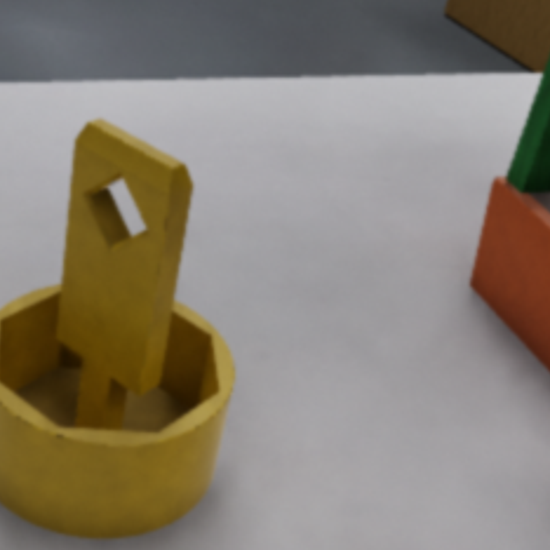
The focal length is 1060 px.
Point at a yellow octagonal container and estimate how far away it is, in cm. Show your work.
Pixel: (97, 353)
Edges: (37, 526), (187, 221)
Span in the image = sqrt((187 - 37)^2 + (526 - 221)^2) = 340 px
True span ≈ 8.5 cm
Distance = focal length * true span / span in the image = 1060 * 8.5 / 340 = 26.5 cm
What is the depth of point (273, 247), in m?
0.389
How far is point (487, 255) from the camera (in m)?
0.374
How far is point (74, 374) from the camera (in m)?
0.305
